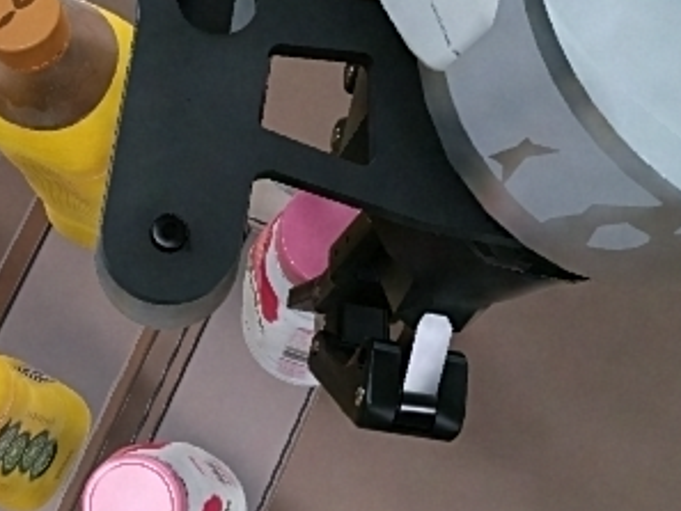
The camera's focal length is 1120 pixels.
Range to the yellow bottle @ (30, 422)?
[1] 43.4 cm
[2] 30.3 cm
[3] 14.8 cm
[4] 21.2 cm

1

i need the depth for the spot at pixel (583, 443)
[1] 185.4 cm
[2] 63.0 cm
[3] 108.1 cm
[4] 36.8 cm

2

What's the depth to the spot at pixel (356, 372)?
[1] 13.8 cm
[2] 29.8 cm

2

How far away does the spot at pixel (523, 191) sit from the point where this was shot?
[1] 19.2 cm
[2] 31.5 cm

1

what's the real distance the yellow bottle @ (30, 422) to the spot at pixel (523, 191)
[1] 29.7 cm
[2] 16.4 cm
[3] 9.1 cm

1

